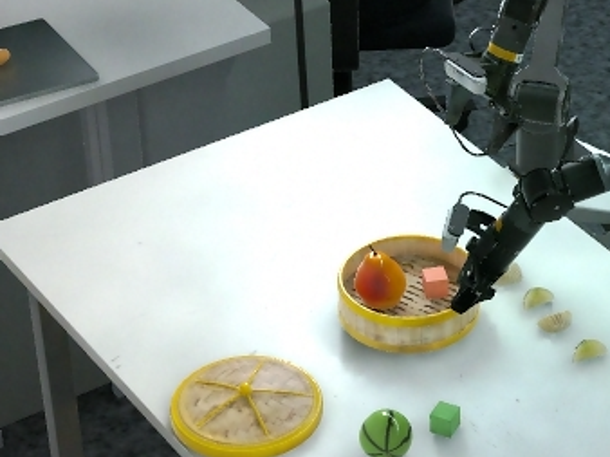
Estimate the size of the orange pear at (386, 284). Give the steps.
Actual span ≈ 8.0 cm
Edges: (357, 270), (404, 293)
Apparent span = √((404 − 357)² + (293 − 270)²) = 52 px
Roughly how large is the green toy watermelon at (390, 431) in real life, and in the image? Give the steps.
Actual span ≈ 7.5 cm
Edges: (367, 455), (405, 417)
Apparent span = √((405 − 367)² + (455 − 417)²) = 54 px
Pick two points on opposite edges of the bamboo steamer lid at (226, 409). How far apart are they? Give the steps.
Actual span ≈ 22.2 cm
Edges: (169, 409), (323, 409)
Apparent span = 323 − 169 = 154 px
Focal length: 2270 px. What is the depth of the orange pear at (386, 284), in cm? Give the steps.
Depth = focal length × actual span ÷ apparent span = 2270 × 8.0 ÷ 52 = 349.2 cm
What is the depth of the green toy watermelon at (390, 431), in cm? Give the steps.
Depth = focal length × actual span ÷ apparent span = 2270 × 7.5 ÷ 54 = 315.3 cm
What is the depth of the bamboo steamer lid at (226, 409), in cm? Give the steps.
Depth = focal length × actual span ÷ apparent span = 2270 × 22.2 ÷ 154 = 327.2 cm
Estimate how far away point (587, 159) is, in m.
3.21
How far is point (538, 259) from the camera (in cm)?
365.2
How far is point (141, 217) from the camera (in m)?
3.71
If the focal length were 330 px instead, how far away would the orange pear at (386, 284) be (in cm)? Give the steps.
Depth = focal length × actual span ÷ apparent span = 330 × 8.0 ÷ 52 = 50.8 cm
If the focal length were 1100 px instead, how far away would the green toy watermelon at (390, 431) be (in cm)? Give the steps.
Depth = focal length × actual span ÷ apparent span = 1100 × 7.5 ÷ 54 = 152.8 cm
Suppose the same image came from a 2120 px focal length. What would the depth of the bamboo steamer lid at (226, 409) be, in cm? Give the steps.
Depth = focal length × actual span ÷ apparent span = 2120 × 22.2 ÷ 154 = 305.6 cm
